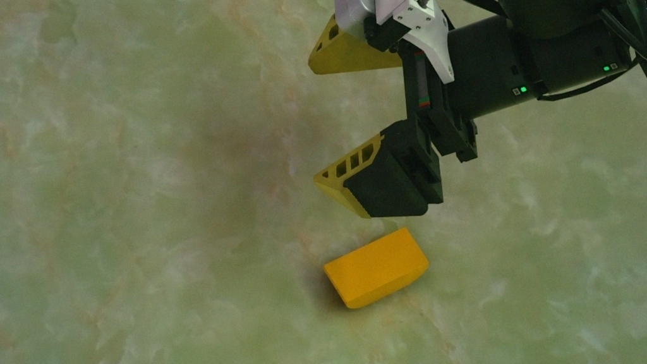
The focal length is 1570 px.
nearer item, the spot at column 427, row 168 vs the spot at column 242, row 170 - the spot at column 427, row 168
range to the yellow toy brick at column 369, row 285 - 104 cm
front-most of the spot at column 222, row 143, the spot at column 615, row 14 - the spot at column 615, row 14
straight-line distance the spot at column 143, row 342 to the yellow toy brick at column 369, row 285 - 15 cm
